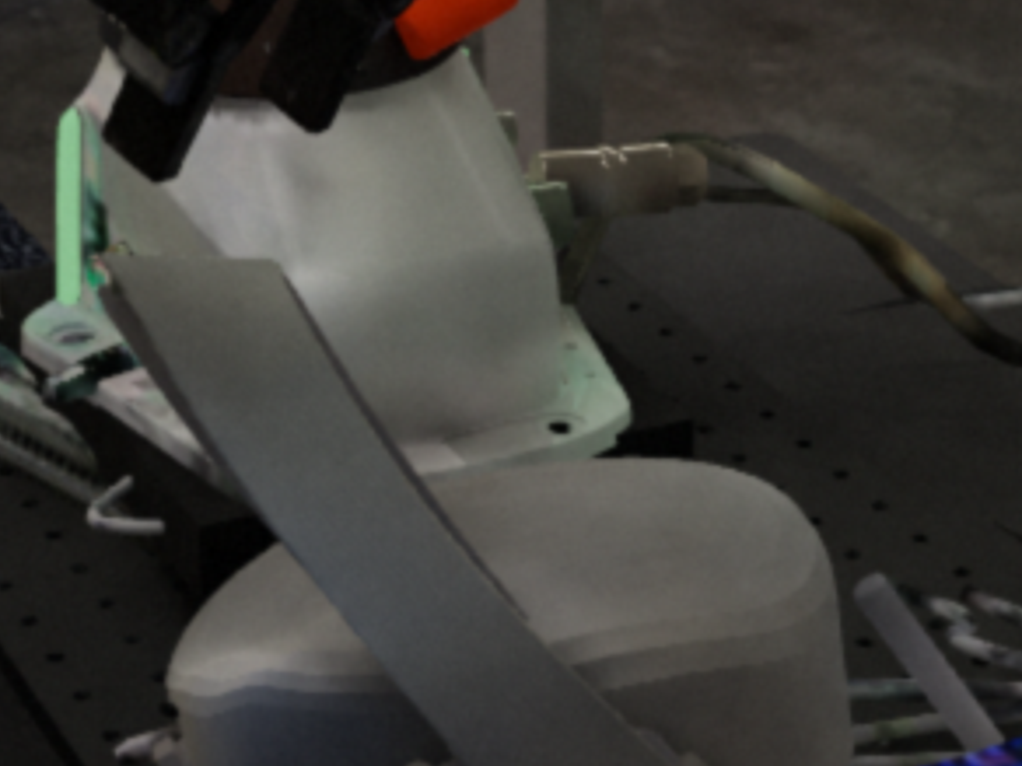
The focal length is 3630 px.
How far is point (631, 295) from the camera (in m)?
1.367
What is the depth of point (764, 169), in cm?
126.7
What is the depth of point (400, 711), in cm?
96.5
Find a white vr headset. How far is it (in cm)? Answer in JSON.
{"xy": [393, 669], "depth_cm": 94.7}
